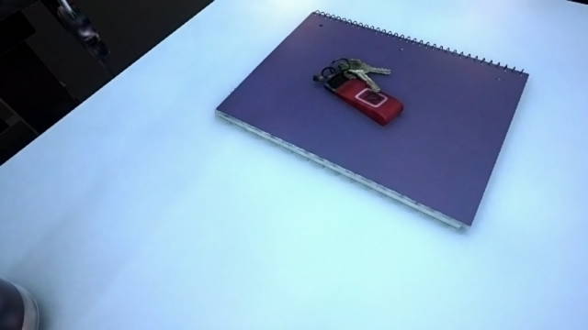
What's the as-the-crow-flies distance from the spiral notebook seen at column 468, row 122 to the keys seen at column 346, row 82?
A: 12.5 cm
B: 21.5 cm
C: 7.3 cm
A
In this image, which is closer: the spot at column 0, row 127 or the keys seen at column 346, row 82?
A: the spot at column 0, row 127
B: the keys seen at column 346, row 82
B
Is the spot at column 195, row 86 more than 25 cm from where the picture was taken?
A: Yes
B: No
A
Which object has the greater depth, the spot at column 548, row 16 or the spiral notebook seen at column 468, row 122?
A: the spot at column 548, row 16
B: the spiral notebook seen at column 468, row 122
A
